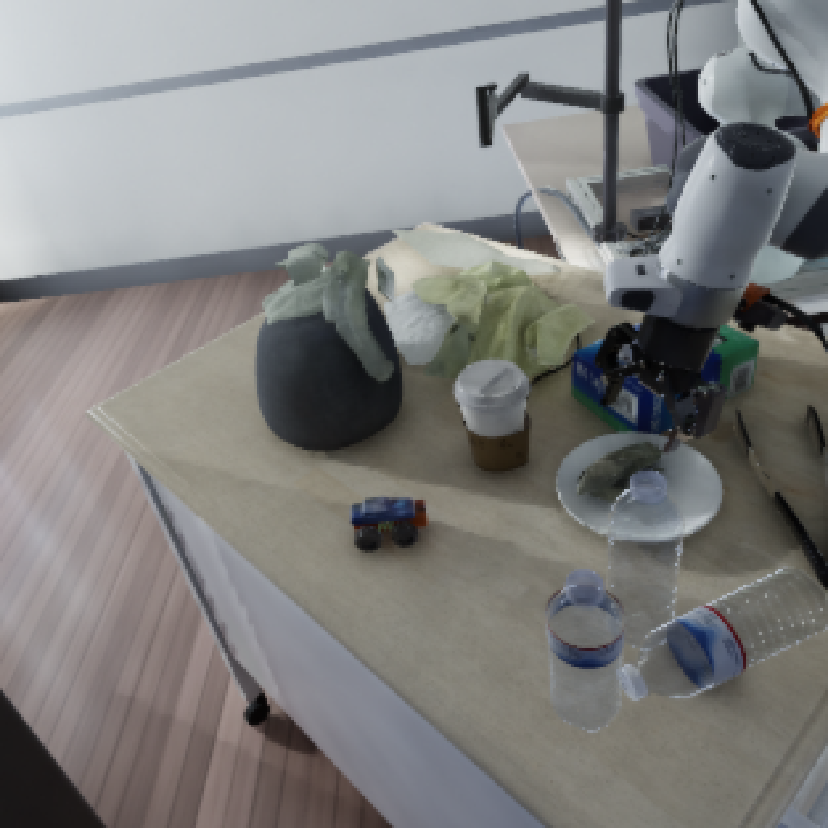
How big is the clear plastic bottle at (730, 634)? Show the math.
True size ≈ 18.6 cm
Edges: (643, 678), (822, 588)
Apparent size = √((822 - 643)² + (678 - 588)²) = 200 px
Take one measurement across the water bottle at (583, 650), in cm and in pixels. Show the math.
True size ≈ 6.0 cm
Edges: (548, 650), (623, 650)
Apparent size = 623 - 548 = 75 px
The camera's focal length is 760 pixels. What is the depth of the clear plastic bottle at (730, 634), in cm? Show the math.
Distance from the camera = focal length · true size / apparent size = 760 · 18.6 / 200 = 70.7 cm
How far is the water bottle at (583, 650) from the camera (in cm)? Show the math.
Distance from the camera = focal length · true size / apparent size = 760 · 6.0 / 75 = 60.8 cm
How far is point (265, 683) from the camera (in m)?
1.474
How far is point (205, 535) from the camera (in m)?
1.213
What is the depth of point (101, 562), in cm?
224.5
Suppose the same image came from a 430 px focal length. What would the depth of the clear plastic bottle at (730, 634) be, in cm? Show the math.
Distance from the camera = focal length · true size / apparent size = 430 · 18.6 / 200 = 40.0 cm
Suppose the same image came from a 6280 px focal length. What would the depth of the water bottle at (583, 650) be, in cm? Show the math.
Distance from the camera = focal length · true size / apparent size = 6280 · 6.0 / 75 = 502.4 cm
